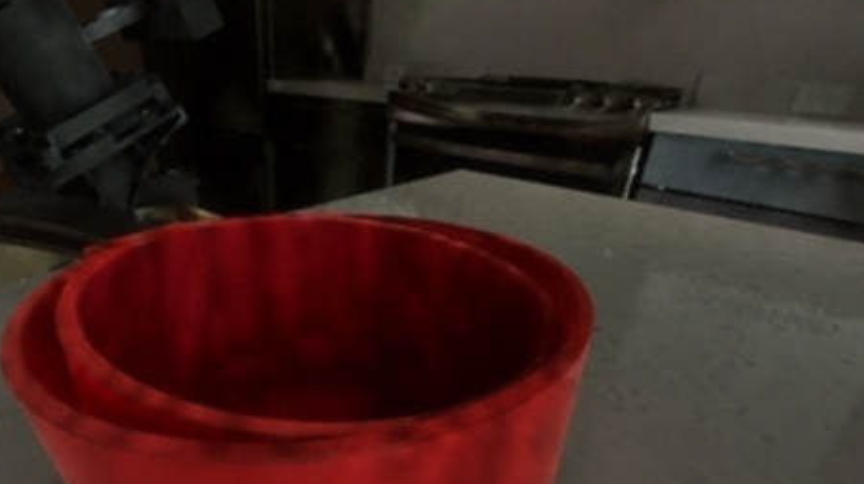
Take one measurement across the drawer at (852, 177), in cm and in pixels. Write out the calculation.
True span ≈ 14.1 cm
Endpoints: (847, 220), (855, 152)
Apparent span = √((855 - 847)² + (220 - 152)²) = 68 px
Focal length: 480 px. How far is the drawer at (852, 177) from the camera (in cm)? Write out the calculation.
Distance = focal length × true span / apparent span = 480 × 14.1 / 68 = 99.5 cm
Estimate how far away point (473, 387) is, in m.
0.081
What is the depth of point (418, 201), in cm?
26.6
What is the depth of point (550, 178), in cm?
130.8
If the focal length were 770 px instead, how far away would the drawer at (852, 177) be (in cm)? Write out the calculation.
Distance = focal length × true span / apparent span = 770 × 14.1 / 68 = 159.7 cm
